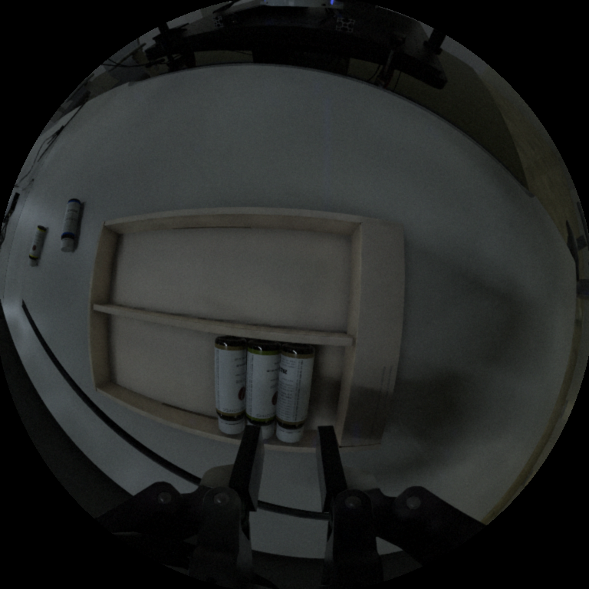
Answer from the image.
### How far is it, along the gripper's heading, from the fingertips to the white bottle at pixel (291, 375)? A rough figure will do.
approximately 5 cm

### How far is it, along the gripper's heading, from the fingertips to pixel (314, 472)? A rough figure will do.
approximately 5 cm

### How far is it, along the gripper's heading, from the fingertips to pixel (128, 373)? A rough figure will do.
approximately 7 cm

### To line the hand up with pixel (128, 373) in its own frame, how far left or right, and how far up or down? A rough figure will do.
left: 17 cm, down: 2 cm

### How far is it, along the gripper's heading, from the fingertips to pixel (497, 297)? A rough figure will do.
approximately 8 cm

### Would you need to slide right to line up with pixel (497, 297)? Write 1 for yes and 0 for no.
1

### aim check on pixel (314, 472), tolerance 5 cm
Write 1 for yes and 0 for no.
0

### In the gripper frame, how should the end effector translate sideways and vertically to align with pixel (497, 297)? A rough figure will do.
right: 24 cm, up: 6 cm

